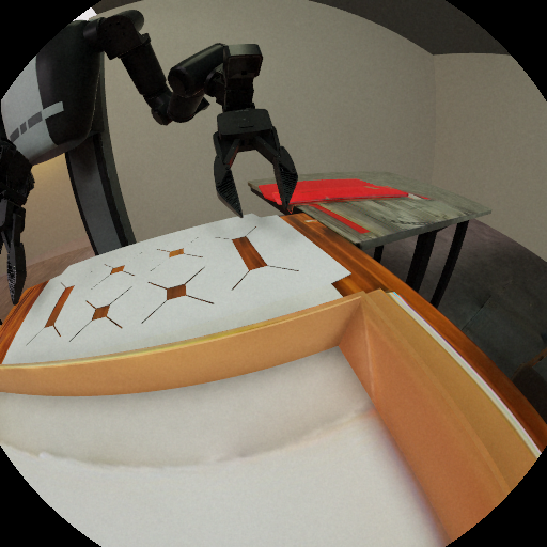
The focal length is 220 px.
In this image, the depth of the flat greyish-white slab at pixel (x=409, y=311) is roughly 20 cm.
The surface at (x=293, y=186) lies at roughly 30 cm from the camera.
In camera coordinates, the red board at pixel (x=348, y=189) has a depth of 63 cm.
The camera is separated from the surface at (x=114, y=330) by 20 cm.
The photo places the surface at (x=177, y=372) at a depth of 12 cm.
The depth of the surface at (x=298, y=335) is 14 cm.
